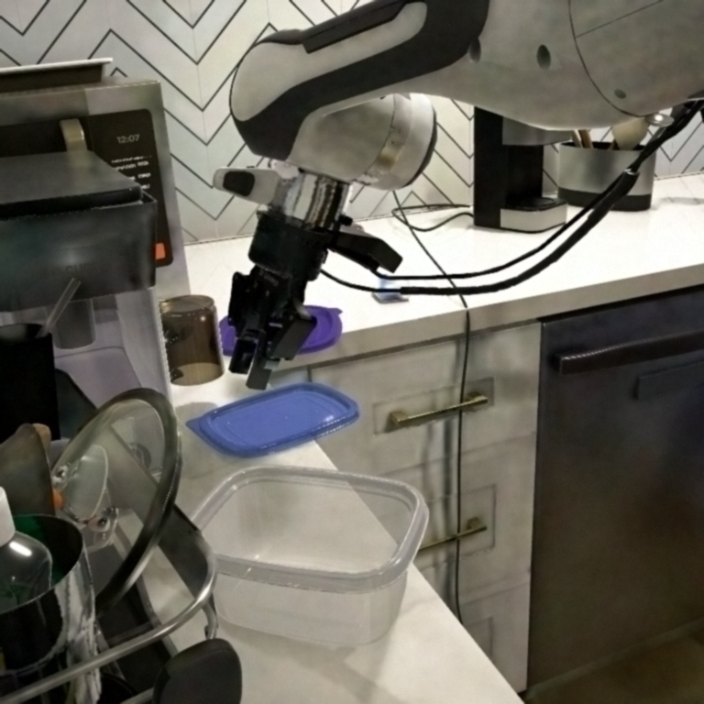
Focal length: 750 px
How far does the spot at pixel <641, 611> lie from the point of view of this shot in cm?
149.6 centimeters
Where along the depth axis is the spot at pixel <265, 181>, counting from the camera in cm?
71.6 centimeters
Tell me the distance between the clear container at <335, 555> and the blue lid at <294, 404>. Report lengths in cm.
27.9 centimeters
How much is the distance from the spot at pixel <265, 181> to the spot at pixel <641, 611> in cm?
122.4 centimeters
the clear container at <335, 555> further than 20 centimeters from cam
yes
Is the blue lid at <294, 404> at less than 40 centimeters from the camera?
no
